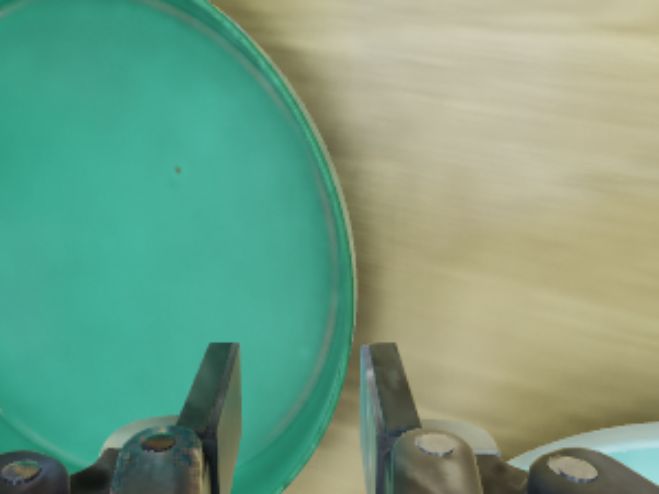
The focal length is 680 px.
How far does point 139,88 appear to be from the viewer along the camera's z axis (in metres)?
0.197

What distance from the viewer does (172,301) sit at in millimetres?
213

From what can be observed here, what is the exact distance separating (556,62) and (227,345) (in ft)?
0.339

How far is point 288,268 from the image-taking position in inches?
7.78

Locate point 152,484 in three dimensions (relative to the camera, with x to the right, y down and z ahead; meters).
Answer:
(-0.023, 0.031, 0.090)

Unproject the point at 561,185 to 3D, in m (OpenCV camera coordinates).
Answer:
(0.058, -0.016, 0.172)

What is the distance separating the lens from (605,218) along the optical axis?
0.171 meters

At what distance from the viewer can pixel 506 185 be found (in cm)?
17.6

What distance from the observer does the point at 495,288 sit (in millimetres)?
183

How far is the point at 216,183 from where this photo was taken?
0.648 ft

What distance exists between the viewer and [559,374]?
184 mm

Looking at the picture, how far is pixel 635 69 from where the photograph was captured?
0.160 meters

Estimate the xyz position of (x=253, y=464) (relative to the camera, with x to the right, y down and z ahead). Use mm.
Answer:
(-24, 68, 216)
